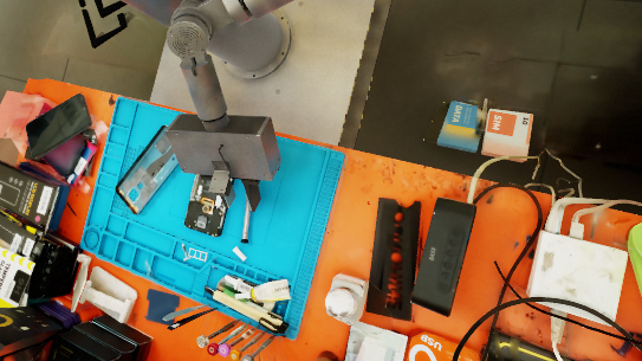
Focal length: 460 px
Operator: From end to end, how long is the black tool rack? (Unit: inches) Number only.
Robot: 6.4
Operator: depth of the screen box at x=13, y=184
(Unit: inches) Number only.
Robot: 35.4
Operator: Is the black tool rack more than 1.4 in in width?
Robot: Yes
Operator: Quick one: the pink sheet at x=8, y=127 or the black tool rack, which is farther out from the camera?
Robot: pink sheet
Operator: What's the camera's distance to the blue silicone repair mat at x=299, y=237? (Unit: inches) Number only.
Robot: 28.6
